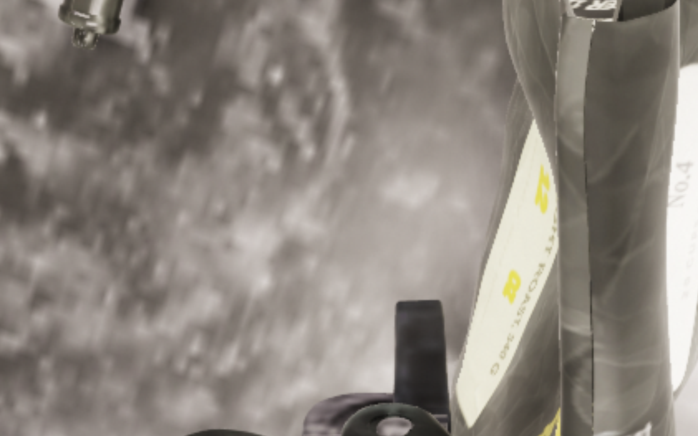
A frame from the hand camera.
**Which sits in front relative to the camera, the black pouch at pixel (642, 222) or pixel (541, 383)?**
The nearer one is the black pouch at pixel (642, 222).

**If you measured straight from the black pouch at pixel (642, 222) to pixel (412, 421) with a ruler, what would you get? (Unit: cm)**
5.5 centimetres or so.

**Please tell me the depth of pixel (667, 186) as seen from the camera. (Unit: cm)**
Close to 16.4 centimetres.

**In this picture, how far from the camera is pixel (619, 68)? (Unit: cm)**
About 14.3 centimetres from the camera.

